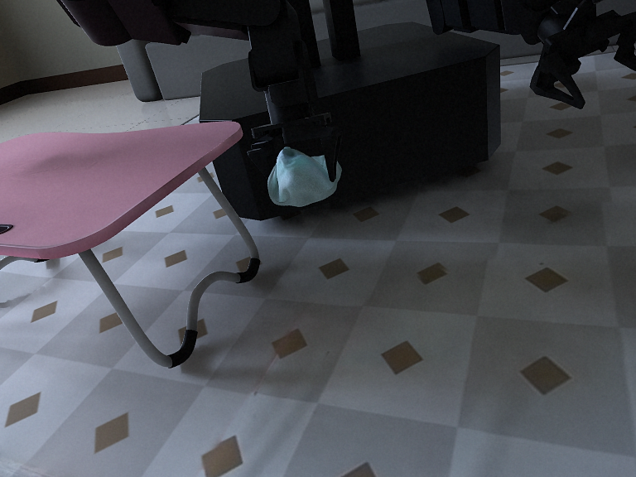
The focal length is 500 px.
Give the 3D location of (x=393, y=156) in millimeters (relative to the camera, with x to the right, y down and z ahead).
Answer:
(149, -162, 982)

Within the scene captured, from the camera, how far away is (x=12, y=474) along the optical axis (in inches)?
24.31

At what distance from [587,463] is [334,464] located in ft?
0.829

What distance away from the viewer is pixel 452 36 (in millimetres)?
1123

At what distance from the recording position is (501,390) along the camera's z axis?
1.899ft

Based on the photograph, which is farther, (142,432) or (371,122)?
(371,122)

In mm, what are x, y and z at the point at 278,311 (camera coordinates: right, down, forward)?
(-62, 116, 790)

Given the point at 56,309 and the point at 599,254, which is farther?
the point at 56,309

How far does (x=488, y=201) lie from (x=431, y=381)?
1.522 feet

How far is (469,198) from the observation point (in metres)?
0.982

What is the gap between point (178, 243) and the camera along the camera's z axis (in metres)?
1.065

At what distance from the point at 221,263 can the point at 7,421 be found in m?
0.414

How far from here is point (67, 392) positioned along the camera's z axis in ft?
2.381

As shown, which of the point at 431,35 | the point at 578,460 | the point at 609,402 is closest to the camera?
the point at 578,460

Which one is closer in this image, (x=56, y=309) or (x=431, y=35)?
(x=56, y=309)

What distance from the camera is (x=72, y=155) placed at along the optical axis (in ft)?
2.796

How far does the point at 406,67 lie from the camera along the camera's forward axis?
967mm

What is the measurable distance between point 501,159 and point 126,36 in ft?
2.598

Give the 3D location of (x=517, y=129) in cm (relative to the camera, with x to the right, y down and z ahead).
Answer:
(49.4, -26.9, 122.9)

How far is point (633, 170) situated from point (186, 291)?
863 millimetres

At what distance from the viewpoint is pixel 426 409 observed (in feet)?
1.894

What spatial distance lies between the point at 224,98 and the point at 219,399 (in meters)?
0.635

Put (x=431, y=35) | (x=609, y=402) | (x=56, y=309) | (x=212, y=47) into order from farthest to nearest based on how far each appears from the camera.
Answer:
(x=212, y=47) > (x=431, y=35) > (x=56, y=309) > (x=609, y=402)
